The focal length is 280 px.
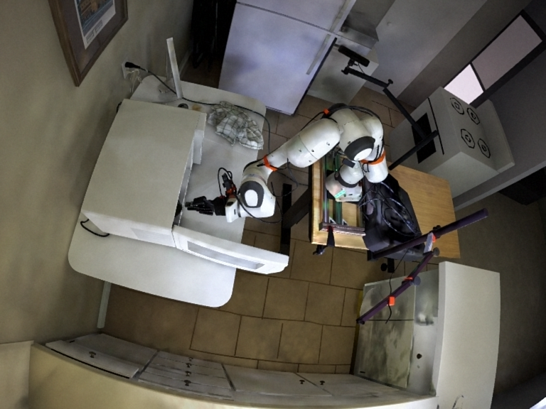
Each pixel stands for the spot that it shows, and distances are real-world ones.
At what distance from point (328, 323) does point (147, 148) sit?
5.857 feet

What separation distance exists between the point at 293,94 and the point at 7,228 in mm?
2220

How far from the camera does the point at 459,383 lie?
1.092 meters

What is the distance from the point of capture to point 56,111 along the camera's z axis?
2.395 feet

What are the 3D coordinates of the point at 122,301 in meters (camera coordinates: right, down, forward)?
(-1.038, 0.670, 1.650)

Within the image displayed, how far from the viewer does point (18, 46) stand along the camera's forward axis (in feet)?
1.393

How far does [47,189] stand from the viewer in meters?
0.792

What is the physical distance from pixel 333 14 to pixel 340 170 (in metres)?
1.099

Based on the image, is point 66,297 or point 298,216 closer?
point 66,297

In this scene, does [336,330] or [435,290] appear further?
[336,330]

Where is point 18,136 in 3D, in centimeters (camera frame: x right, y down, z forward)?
(-74.6, -19.9, 55.5)

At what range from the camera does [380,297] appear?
5.857 ft

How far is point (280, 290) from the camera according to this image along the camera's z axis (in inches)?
78.67

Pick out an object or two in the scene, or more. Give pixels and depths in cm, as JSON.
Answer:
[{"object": "white microwave", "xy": [138, 171], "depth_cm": 93.9}, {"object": "white checked towel", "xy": [224, 116], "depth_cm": 144.6}]

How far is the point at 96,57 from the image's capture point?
0.852m

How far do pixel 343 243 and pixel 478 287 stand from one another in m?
0.966

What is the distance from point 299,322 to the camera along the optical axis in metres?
1.949

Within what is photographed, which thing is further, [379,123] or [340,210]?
[340,210]
